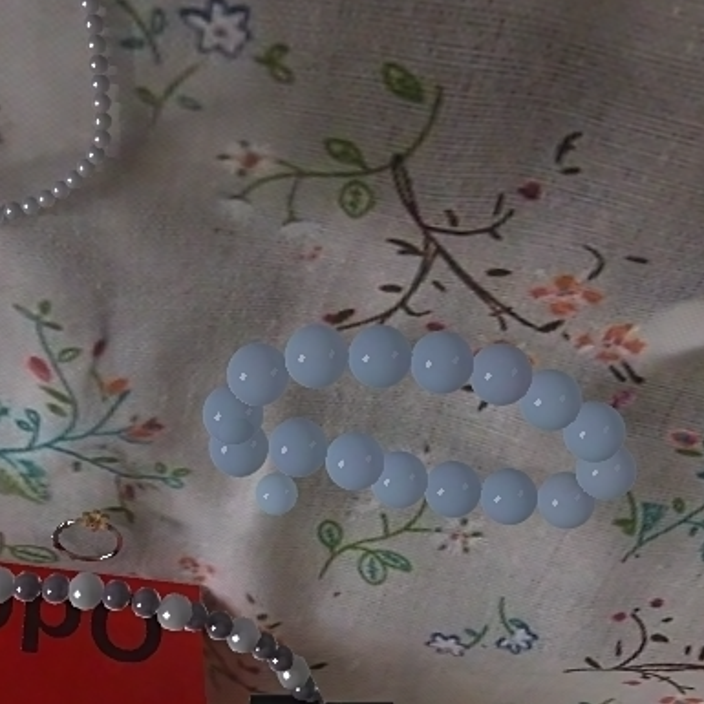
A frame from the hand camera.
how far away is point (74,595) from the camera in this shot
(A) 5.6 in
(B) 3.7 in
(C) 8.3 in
B
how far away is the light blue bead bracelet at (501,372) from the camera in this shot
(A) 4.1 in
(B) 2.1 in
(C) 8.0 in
C
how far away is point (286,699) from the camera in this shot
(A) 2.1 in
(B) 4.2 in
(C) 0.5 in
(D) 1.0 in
B
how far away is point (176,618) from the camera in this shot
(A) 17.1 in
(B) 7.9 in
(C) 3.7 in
C
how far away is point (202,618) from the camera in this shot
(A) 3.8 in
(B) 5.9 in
A
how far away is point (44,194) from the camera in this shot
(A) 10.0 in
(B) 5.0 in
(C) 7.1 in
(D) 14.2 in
C
